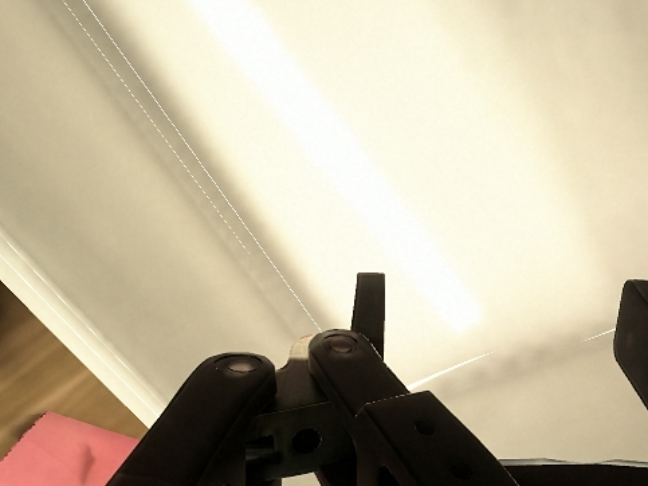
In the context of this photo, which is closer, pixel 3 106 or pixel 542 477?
pixel 542 477

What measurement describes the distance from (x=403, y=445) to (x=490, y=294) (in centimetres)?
23.4

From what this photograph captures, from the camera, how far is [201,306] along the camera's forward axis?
0.270 metres

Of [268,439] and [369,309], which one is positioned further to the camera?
[369,309]

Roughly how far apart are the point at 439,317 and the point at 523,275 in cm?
4.6

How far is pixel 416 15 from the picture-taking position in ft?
0.814

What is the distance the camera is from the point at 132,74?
270 mm

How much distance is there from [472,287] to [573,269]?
4.7cm

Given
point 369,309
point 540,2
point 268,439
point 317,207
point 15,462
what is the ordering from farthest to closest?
point 15,462 → point 317,207 → point 540,2 → point 369,309 → point 268,439

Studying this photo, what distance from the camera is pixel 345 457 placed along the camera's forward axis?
0.399 feet

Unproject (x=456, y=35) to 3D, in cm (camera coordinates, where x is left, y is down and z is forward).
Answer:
(-5.0, -7.8, 25.0)

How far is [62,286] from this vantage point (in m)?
0.212

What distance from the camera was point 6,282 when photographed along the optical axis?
20.8 cm

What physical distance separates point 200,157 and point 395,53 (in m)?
0.093

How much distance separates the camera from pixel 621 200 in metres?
0.281

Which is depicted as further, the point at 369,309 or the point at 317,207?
the point at 317,207

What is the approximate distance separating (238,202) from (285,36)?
0.250 ft

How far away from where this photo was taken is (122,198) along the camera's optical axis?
25.1 centimetres

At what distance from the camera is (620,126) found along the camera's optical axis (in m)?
0.263

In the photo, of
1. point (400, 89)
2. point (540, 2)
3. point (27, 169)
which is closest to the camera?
point (27, 169)

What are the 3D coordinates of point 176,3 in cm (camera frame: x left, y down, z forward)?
(5.4, -8.9, 25.4)

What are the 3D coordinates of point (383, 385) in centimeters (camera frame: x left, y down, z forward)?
(-1.0, 2.4, 10.9)

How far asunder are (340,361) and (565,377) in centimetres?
22.9
